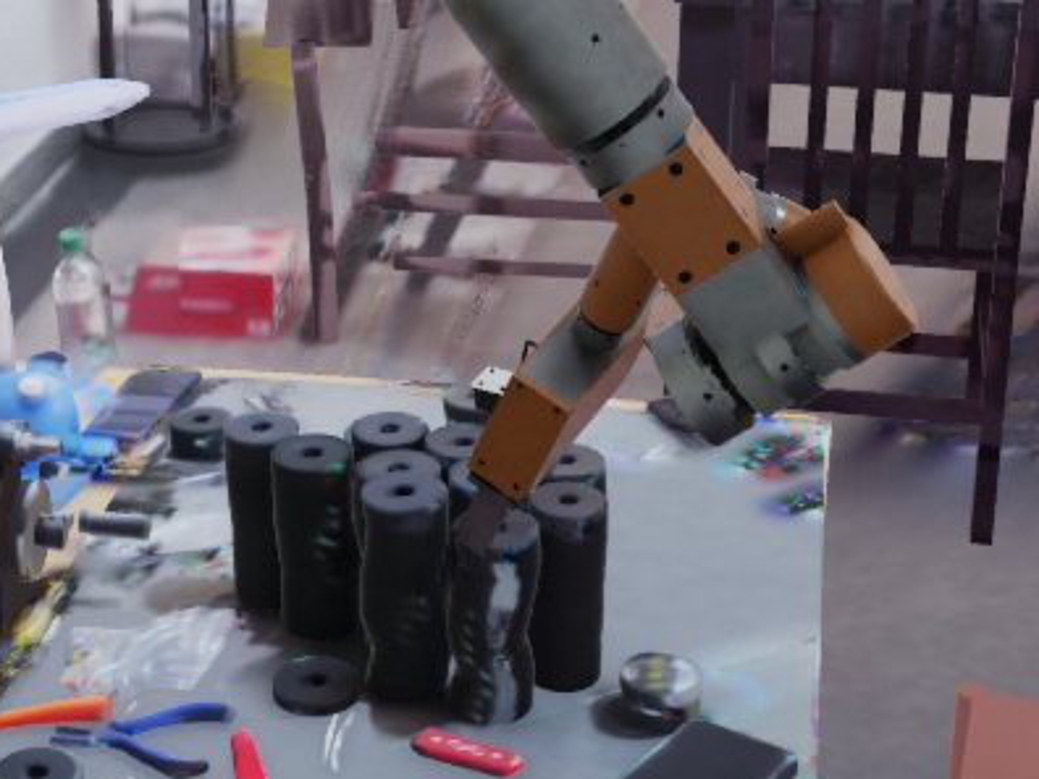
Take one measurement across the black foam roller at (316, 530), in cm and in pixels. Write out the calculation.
Actual size ~ 15.8 cm
Endpoints: (309, 433), (324, 639)
Size in the image = sqrt((324 - 309)**2 + (639 - 433)**2) = 207 px
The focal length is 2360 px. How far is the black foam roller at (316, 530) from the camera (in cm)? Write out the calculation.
Distance from the camera = focal length * actual size / size in the image = 2360 * 15.8 / 207 = 180.1 cm
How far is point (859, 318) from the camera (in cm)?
108.0
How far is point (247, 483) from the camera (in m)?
1.804
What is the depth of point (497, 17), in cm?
103.2
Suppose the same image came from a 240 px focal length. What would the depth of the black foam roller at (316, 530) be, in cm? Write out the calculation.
Distance from the camera = focal length * actual size / size in the image = 240 * 15.8 / 207 = 18.3 cm
